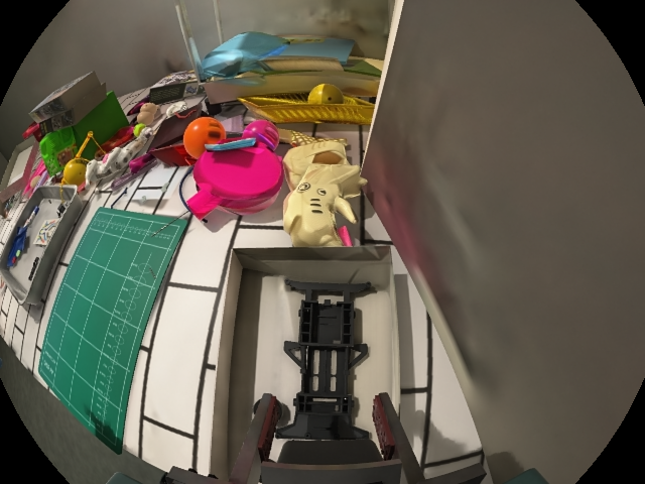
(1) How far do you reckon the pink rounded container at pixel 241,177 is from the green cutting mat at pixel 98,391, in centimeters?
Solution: 31.2 centimeters
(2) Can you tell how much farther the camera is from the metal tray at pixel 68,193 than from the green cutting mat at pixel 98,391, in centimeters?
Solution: 12.7 centimeters
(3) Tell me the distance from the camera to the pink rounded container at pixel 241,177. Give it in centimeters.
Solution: 25.0 centimeters
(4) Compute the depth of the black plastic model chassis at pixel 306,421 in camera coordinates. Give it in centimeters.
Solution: 16.1 centimeters
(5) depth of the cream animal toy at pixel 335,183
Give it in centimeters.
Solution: 23.9 centimeters
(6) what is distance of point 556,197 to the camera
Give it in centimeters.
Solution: 7.6 centimeters
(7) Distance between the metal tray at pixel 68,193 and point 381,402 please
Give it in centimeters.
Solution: 59.1 centimeters
